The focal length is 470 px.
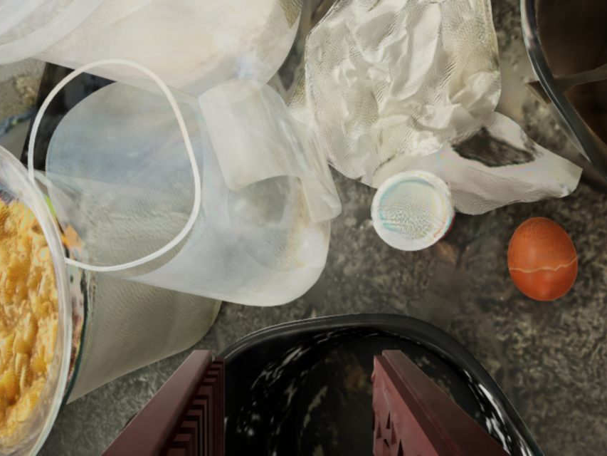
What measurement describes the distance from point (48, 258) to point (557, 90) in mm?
286

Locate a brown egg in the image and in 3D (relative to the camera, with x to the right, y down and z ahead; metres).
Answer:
(547,239), at (0.164, 0.008, 0.322)

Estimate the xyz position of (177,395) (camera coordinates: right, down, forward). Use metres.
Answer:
(-0.020, 0.027, 0.074)

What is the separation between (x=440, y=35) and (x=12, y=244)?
0.32m

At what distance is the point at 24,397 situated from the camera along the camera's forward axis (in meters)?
0.27

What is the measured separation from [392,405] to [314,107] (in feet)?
1.02

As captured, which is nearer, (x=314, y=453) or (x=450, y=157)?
(x=450, y=157)

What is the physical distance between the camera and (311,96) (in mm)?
366

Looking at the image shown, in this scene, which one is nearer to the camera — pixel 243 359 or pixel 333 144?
pixel 243 359

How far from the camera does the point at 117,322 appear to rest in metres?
0.32

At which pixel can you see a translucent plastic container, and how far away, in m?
(245, 191), 0.261 m

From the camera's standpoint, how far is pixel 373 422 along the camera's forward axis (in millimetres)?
97

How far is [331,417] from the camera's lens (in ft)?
1.27

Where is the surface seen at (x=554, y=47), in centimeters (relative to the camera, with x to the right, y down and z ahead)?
(15.9, -11.4, 30.2)

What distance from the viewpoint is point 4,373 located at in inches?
11.15

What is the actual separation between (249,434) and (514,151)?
0.943 ft

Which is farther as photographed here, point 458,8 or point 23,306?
point 458,8

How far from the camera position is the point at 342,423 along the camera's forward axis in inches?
15.13

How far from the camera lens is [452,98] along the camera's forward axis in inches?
13.82
